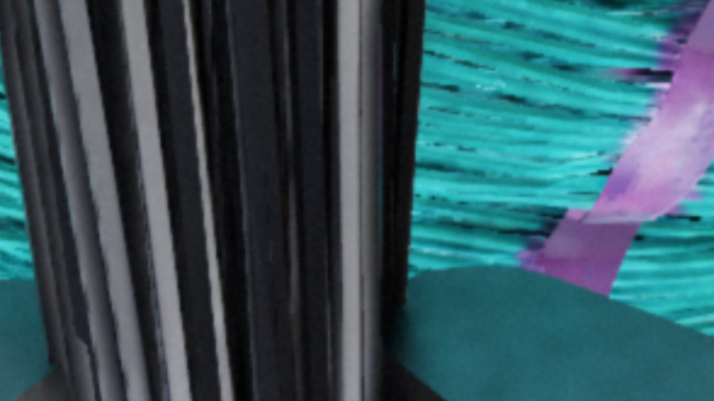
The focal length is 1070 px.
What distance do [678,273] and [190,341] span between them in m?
0.131

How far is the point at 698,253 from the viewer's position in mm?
190

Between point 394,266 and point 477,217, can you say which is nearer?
point 394,266

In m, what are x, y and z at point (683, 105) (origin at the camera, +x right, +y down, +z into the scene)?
(0.051, -0.015, 0.168)

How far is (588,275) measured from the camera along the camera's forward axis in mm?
186

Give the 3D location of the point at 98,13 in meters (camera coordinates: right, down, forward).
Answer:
(-0.017, -0.013, 0.071)

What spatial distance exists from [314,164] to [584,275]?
0.395ft

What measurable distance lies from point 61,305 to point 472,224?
0.115 meters

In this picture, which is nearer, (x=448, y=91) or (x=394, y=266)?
(x=394, y=266)

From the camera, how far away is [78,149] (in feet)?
0.242

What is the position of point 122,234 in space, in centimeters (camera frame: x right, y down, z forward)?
(-1.6, 0.2, 7.4)

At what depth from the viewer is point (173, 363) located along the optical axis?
0.257ft

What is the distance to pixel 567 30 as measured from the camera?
164 millimetres

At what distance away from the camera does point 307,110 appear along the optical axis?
0.073 m

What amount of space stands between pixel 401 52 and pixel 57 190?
2.9 cm

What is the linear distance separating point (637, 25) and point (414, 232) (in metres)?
0.049

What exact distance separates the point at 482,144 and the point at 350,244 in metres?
0.092

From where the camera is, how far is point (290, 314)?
7.8 cm

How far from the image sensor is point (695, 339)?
0.292 feet

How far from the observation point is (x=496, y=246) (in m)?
0.185
